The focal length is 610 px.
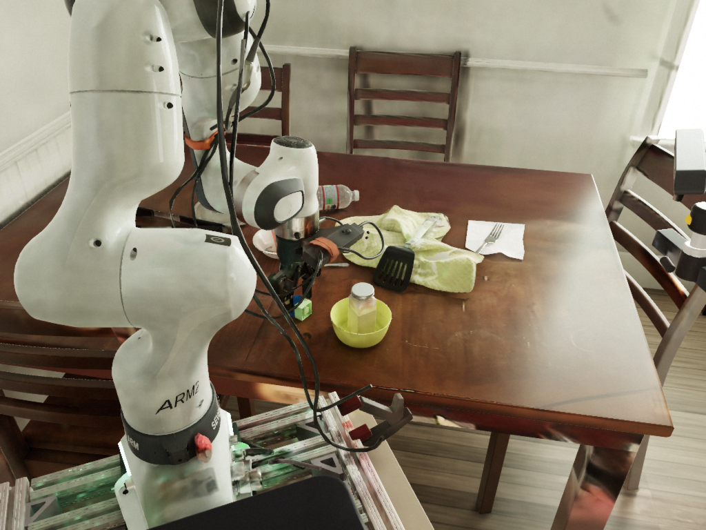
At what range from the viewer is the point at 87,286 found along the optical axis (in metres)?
0.62

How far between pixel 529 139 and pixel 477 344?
1.43m

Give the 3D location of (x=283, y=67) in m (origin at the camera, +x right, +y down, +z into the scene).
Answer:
(-0.235, -0.668, 2.061)

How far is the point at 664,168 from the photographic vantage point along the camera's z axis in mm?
1529

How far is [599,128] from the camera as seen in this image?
2.31 meters

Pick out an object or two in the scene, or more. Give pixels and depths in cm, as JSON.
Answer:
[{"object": "chair", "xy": [376, 63], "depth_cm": 226.7}, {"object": "spatula", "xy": [403, 252], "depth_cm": 134.5}, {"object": "yellow bowl", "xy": [338, 317], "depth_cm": 122.2}]

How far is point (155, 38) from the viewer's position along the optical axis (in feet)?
1.99

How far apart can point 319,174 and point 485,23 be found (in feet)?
3.00

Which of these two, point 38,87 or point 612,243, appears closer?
point 612,243

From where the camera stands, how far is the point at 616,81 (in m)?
2.21

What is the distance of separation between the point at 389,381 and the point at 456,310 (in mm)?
260

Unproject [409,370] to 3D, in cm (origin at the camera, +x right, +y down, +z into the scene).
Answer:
(10.6, 19.7, 112.8)

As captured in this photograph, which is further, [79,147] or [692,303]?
[692,303]

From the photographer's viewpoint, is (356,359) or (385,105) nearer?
(356,359)

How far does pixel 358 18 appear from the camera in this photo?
2251 millimetres

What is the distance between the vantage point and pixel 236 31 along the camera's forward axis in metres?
0.68

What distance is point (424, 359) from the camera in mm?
1153

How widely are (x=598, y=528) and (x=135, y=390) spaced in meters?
1.02
